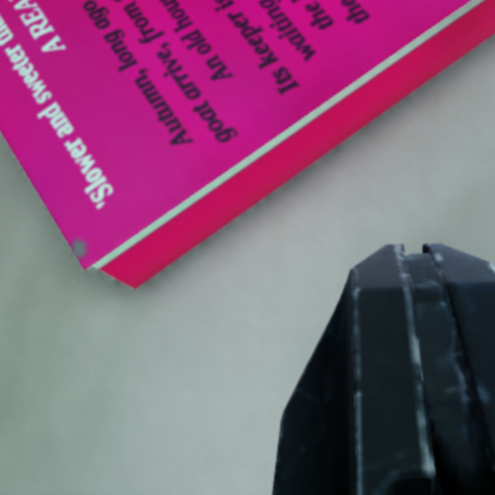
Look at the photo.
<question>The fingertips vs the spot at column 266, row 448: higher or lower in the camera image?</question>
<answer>Higher</answer>
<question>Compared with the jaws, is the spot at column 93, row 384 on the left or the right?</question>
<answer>Left</answer>
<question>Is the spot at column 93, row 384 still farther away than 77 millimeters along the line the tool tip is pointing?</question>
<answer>No</answer>
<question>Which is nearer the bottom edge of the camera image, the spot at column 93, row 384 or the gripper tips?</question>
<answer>The spot at column 93, row 384</answer>
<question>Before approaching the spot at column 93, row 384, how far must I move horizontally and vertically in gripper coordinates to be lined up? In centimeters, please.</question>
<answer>7 centimeters left and 6 centimeters down</answer>
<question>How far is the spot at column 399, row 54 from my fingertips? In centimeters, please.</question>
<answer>7 centimeters</answer>
